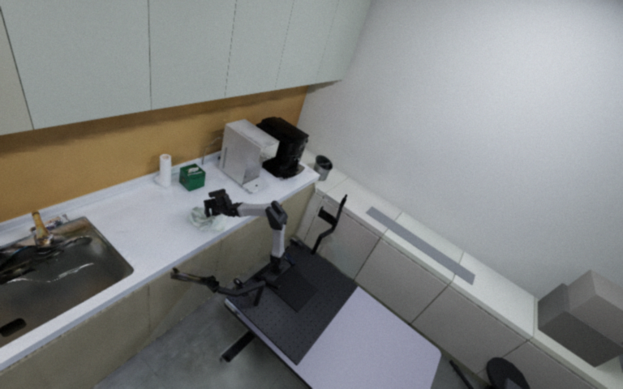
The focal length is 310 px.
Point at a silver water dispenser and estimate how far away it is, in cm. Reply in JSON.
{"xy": [244, 147], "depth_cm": 198.6}
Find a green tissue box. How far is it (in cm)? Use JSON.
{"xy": [195, 179], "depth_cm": 194.4}
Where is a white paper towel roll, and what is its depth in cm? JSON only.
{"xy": [166, 177], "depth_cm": 188.2}
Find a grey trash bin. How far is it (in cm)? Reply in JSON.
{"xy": [324, 164], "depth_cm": 272.7}
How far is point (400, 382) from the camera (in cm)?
151.6
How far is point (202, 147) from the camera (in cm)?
217.0
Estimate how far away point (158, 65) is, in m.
1.23
